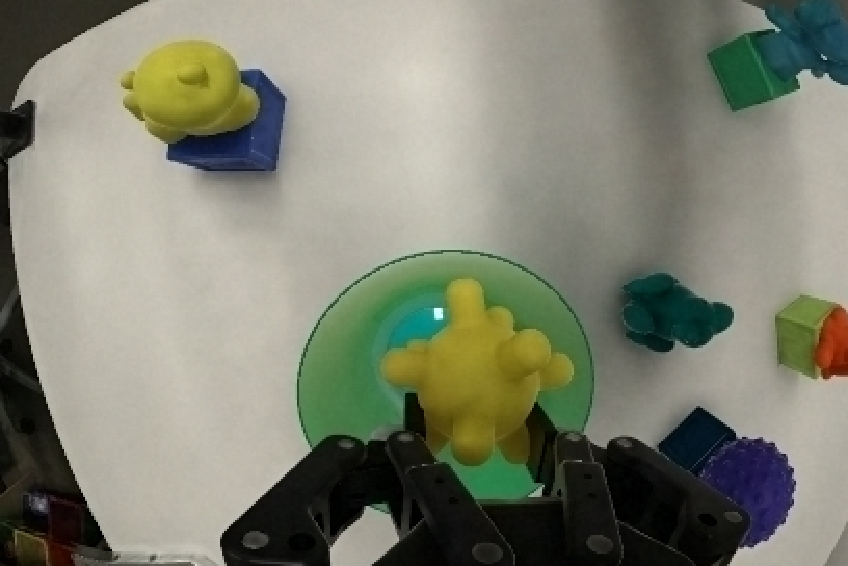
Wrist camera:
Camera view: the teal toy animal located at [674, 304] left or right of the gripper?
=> right
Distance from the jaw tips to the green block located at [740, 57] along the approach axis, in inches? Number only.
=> 2.7
